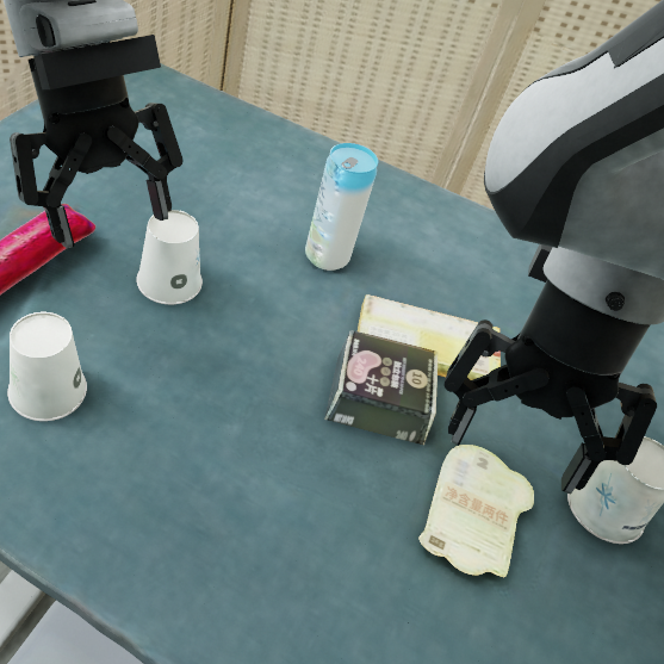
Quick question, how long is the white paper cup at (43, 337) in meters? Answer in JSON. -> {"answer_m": 0.100}
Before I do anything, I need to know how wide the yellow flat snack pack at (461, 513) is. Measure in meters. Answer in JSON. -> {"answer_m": 0.074}
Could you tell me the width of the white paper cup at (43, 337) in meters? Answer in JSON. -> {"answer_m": 0.062}
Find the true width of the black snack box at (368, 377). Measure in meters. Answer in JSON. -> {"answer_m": 0.101}
